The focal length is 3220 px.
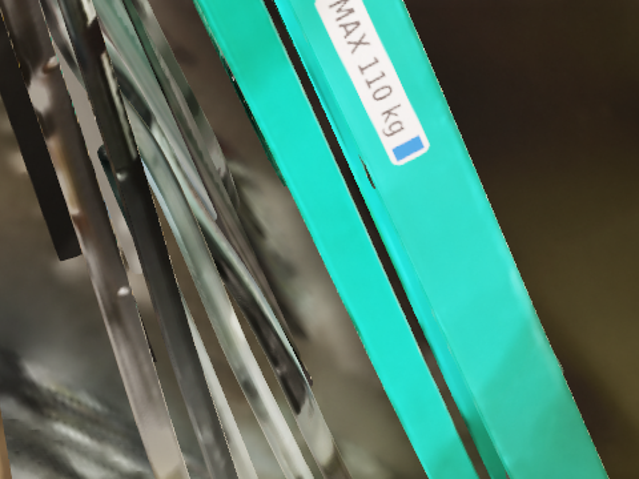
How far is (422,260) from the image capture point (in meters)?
2.601

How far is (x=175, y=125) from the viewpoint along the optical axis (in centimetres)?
266.9

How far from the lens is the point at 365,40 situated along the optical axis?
7.894ft

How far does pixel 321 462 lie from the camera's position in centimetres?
286.6

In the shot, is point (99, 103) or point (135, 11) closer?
point (99, 103)

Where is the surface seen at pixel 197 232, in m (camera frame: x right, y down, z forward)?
(-0.097, -0.006, 2.564)

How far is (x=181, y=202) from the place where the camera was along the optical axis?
2.531m

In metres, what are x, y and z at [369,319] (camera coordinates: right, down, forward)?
(0.041, 0.066, 2.635)

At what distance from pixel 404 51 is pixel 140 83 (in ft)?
0.808

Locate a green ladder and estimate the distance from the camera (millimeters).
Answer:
[342,43], 2400 millimeters

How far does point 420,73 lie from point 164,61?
58.7cm

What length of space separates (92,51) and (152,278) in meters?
0.271

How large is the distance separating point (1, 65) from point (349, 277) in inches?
20.99

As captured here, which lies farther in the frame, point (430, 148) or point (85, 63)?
point (430, 148)

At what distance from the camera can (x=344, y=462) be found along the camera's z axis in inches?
113.73

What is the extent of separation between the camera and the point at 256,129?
10.401ft

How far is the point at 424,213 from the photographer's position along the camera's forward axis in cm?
256.3
